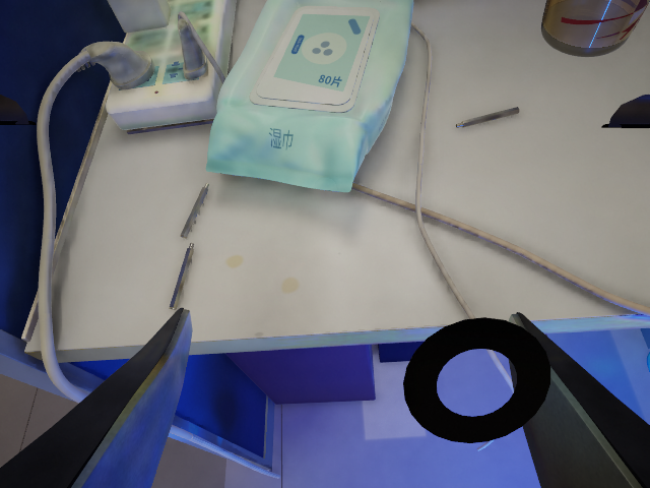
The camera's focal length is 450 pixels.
Input: What's the distance to the point at (304, 111) from the camera position in cm?
Output: Close to 32.2 centimeters.
Input: Find the distance between the point at (180, 0) and the camera. Measure in cm.
Output: Looks like 43.9 centimeters.
Input: Of the grey plug at (106, 54) and the point at (578, 395), which lies nearer to the camera?
Output: The point at (578, 395), by the look of it.
Input: Can you see whether the point at (504, 246) or the point at (318, 31) is farther from the camera?
Output: Probably the point at (318, 31).
Input: So how far away from us is the small plug at (196, 67) in this picture in cm?
Output: 36.6 centimeters from the camera.
